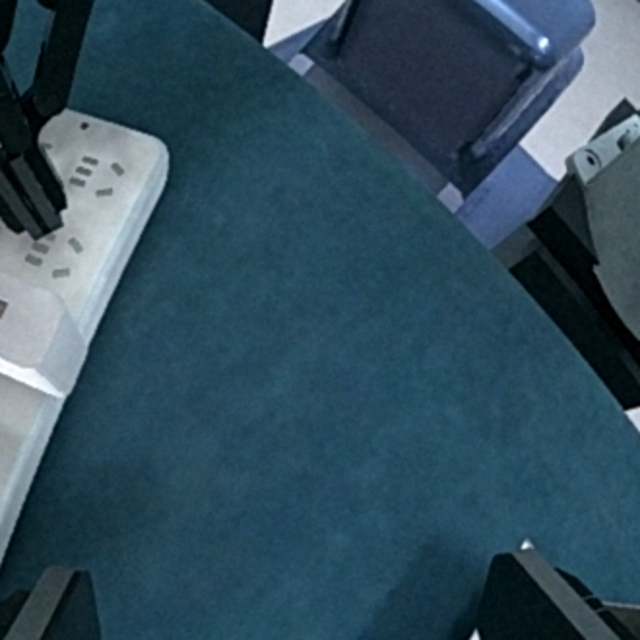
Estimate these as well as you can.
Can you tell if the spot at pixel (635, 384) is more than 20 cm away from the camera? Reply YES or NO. YES
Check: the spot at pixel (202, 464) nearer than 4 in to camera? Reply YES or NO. NO
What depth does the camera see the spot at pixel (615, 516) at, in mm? Around 266 mm
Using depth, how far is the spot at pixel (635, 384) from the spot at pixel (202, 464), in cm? Around 28.7 cm
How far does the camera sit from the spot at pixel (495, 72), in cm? Around 39.5 cm
